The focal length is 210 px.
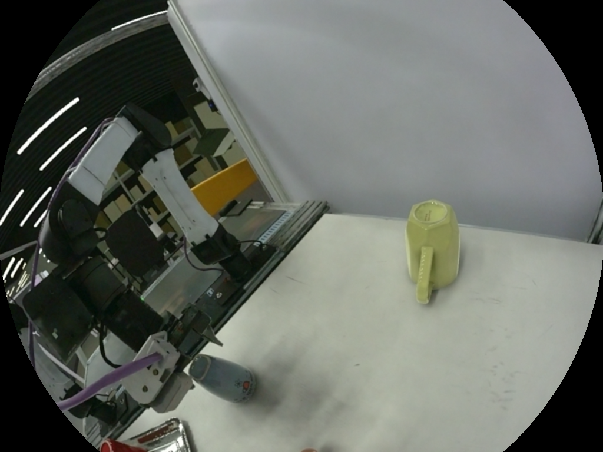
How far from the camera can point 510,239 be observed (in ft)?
0.748

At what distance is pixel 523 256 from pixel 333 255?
1.202 ft

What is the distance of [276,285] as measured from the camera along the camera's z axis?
42.5 cm

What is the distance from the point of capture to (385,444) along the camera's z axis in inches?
4.90

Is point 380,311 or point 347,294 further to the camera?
point 347,294

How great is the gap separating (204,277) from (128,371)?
543mm

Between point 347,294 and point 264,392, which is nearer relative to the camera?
point 264,392

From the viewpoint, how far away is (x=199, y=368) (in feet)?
0.708

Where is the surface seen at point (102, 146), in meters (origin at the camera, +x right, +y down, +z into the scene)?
(-0.277, -0.110, 0.182)

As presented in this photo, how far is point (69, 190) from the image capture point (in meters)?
0.118

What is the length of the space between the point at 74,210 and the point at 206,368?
24.2 cm

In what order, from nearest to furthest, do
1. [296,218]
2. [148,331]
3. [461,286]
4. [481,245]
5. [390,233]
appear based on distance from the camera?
[148,331], [461,286], [481,245], [390,233], [296,218]

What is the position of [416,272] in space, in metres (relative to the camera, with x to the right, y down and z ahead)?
(0.163, 0.066, 0.262)

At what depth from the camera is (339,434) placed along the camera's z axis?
0.511 ft

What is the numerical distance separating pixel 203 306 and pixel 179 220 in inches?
9.39

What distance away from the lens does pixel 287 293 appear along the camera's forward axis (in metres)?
0.392

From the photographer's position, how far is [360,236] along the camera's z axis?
1.412ft

